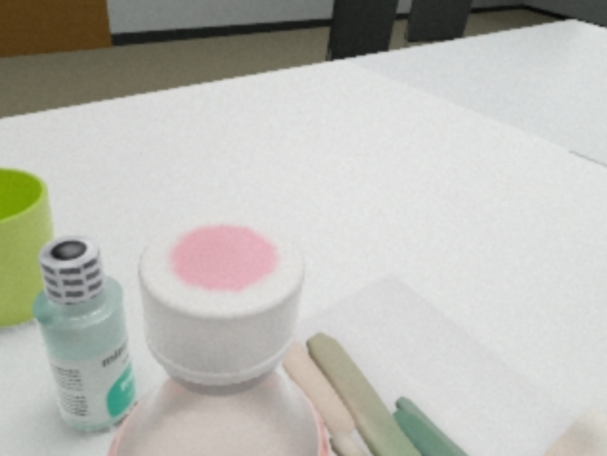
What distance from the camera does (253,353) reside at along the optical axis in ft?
0.277

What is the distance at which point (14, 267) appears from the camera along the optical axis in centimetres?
31.1

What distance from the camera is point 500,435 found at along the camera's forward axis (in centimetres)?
30.0

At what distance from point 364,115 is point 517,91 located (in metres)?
0.471

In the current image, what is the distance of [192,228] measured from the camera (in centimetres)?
9.4

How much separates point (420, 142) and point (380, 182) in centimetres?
16.2

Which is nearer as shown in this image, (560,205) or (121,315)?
(121,315)

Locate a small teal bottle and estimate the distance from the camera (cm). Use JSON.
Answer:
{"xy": [85, 334], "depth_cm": 23.8}

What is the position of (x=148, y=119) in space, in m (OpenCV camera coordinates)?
(-0.205, -0.146, 0.637)

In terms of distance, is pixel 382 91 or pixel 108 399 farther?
pixel 382 91

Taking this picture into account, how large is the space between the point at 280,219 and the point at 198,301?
0.405 metres

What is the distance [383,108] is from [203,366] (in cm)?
76.1

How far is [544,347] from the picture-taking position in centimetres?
37.2

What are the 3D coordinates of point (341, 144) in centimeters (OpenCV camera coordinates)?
(5.6, -11.9, 64.8)

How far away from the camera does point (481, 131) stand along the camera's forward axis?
76.1 cm

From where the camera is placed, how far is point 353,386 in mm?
313

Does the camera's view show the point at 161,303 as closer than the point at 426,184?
Yes

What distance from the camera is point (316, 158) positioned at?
60.5 cm
